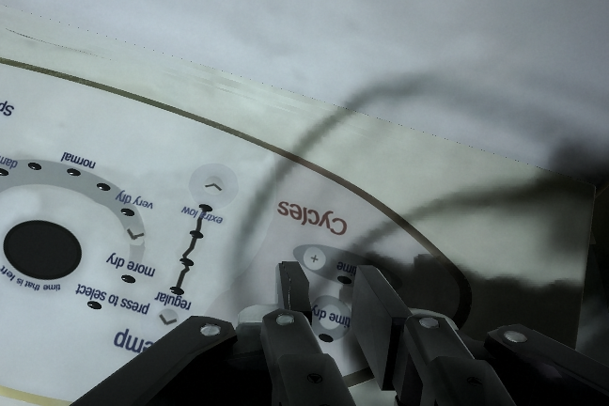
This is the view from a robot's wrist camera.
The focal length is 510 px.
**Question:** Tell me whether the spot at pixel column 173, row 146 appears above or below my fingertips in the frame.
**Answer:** Above

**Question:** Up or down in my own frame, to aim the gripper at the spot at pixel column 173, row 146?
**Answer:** Up

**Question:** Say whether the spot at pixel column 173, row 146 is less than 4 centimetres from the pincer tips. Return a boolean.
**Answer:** False

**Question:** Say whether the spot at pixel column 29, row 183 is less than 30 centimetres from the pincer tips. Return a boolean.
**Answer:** True

